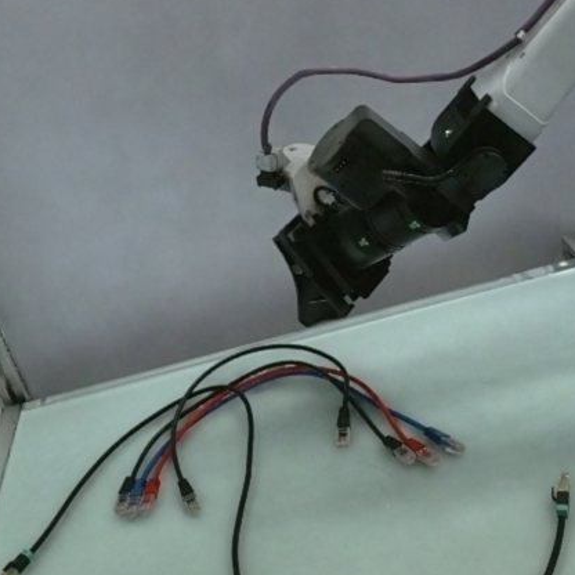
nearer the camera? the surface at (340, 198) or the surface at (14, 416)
The surface at (340, 198).

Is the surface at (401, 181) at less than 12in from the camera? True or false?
False.

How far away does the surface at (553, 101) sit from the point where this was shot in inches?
26.2in.

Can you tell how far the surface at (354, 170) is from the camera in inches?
27.1in.

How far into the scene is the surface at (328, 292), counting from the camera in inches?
31.2in.

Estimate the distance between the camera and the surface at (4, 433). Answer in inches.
40.9in.

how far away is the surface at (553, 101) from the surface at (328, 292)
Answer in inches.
10.2in.

